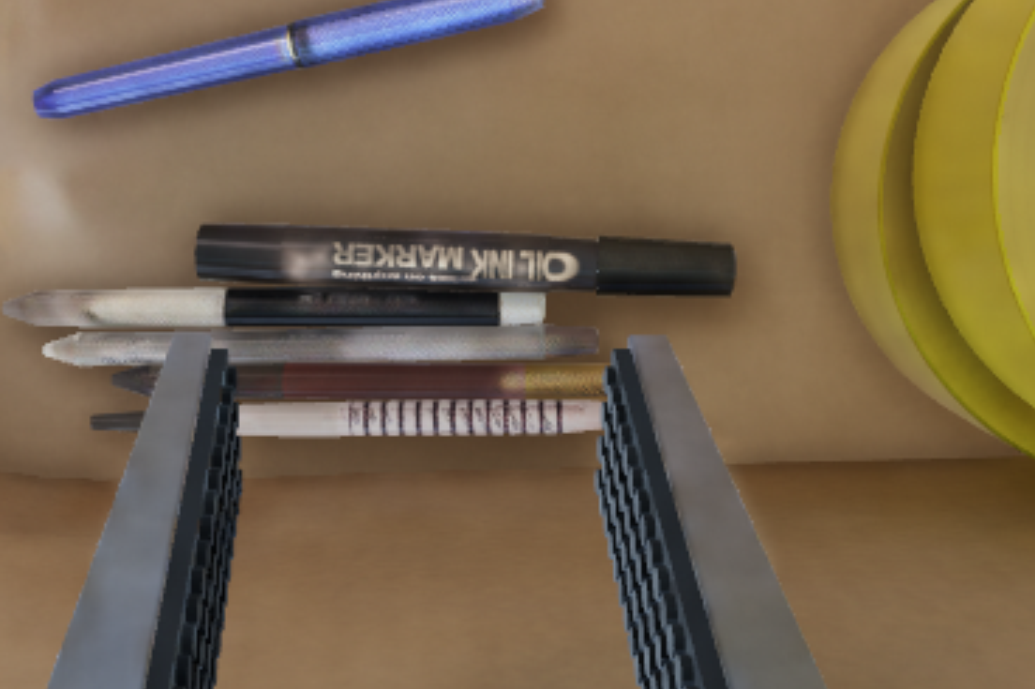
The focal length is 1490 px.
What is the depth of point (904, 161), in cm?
30.8
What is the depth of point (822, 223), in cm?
37.0
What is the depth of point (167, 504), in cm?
14.3
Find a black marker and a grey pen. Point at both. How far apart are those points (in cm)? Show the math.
Black marker: at (395, 254), depth ~ 36.6 cm
Grey pen: at (372, 341), depth ~ 37.4 cm
Gap in the image plane ~ 2.3 cm
Depth gap = 37.4 - 36.6 = 0.8 cm
Distance = sqrt(gap in the image plane**2 + depth gap**2) = sqrt(2.3**2 + 0.8**2) = 2.4 cm
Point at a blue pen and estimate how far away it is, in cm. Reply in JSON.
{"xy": [347, 40], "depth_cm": 37.1}
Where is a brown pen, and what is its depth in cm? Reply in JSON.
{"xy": [262, 386], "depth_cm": 37.8}
